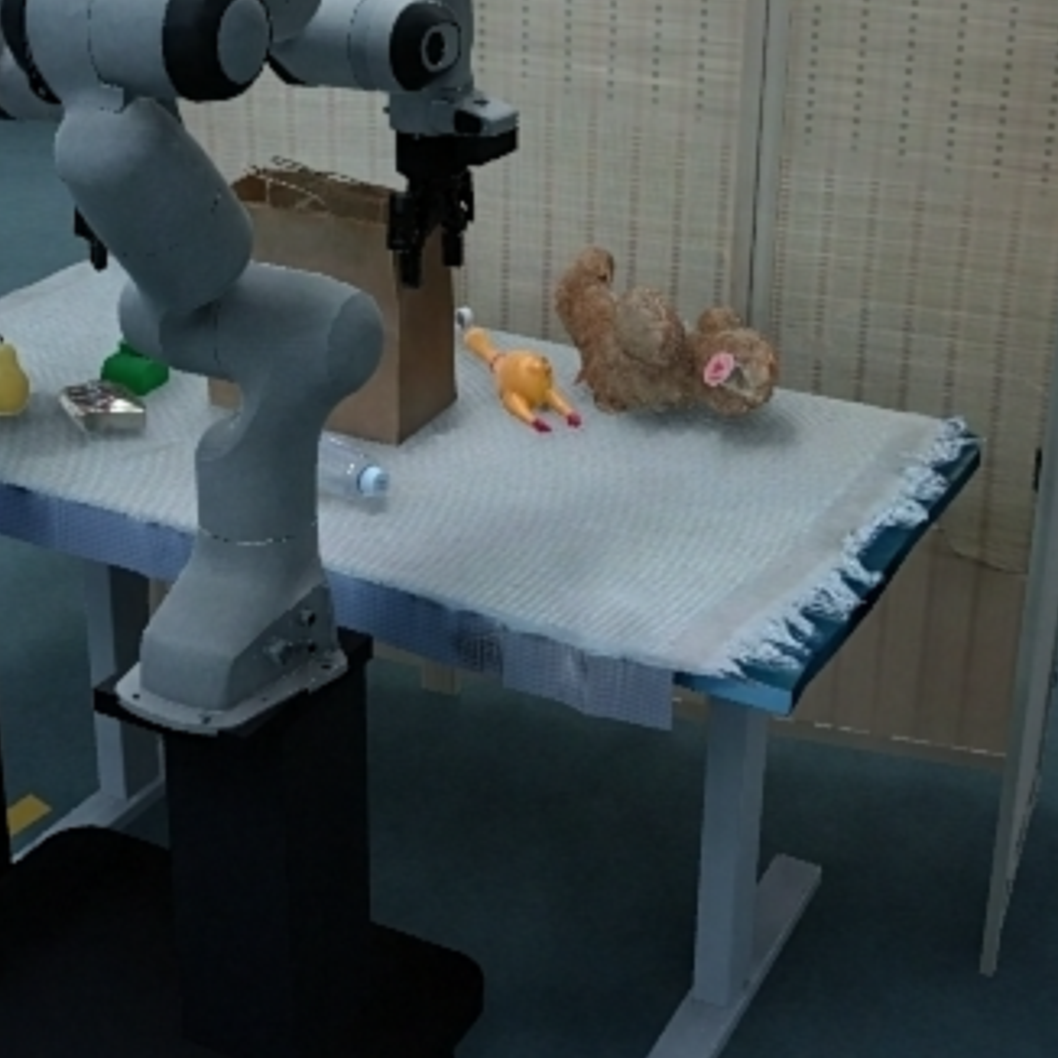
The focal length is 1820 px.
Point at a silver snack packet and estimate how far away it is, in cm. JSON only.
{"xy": [86, 407], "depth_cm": 222.9}
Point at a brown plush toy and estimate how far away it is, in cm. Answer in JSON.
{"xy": [676, 358], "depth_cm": 231.7}
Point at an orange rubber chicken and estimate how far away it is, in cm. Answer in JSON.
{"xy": [517, 381], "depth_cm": 235.4}
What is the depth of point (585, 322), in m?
2.369
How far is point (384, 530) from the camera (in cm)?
203.2
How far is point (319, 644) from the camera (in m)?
1.723
